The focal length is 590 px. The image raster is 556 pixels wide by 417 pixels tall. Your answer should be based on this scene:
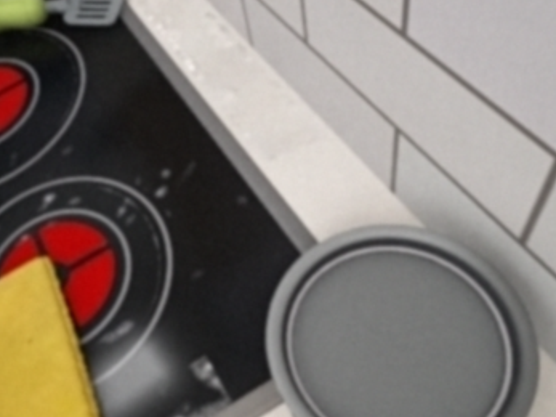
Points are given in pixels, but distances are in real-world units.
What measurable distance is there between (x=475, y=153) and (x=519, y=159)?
0.052 feet

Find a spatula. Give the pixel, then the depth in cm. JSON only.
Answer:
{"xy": [16, 10], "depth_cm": 28.8}

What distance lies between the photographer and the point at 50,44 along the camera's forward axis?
29.4 cm

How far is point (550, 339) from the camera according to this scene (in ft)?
0.595

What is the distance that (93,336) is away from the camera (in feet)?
0.672

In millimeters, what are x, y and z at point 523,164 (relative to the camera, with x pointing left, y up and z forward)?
(-56, 10, 146)

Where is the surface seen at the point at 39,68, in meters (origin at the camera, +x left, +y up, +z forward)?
(0.122, 0.072, 0.285)

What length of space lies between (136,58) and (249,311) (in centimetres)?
14.5

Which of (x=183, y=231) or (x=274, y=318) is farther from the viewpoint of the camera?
(x=183, y=231)

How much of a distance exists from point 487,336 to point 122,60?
0.204 metres

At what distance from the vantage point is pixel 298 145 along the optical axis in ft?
0.788

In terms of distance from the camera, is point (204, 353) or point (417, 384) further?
point (204, 353)

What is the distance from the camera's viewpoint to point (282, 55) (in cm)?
24.4

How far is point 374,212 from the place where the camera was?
22.0 centimetres

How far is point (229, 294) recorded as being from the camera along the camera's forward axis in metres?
0.208

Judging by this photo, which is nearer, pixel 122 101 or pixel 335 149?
pixel 335 149

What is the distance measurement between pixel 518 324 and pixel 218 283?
0.096m

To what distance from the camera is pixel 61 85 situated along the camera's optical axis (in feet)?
0.905
